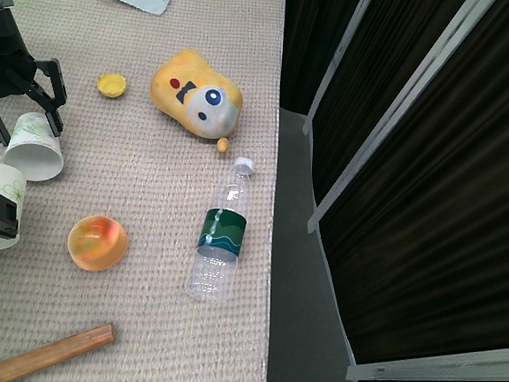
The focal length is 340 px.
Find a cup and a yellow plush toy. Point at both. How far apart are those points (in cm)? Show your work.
Cup: pixel (28, 155), depth ~ 52.2 cm
Yellow plush toy: pixel (180, 77), depth ~ 53.3 cm
Difference in the image plane ~ 26.0 cm
Depth difference = 53.3 - 52.2 = 1.1 cm
Distance = sqrt(difference in the image plane**2 + depth difference**2) = sqrt(26.0**2 + 1.1**2) = 26.0 cm
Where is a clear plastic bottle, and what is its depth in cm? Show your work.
Position in the image: (224, 231)
Edges: (205, 298), (240, 156)
Apparent span = sqrt((240 - 205)**2 + (298 - 156)**2) = 146 px
Actual span ~ 21.9 cm
Depth = focal length * actual span / apparent span = 340 * 21.9 / 146 = 51.0 cm
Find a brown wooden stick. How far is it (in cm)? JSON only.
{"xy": [76, 345], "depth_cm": 40.9}
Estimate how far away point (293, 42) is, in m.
1.230
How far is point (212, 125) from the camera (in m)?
0.551
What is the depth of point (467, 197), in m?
0.554
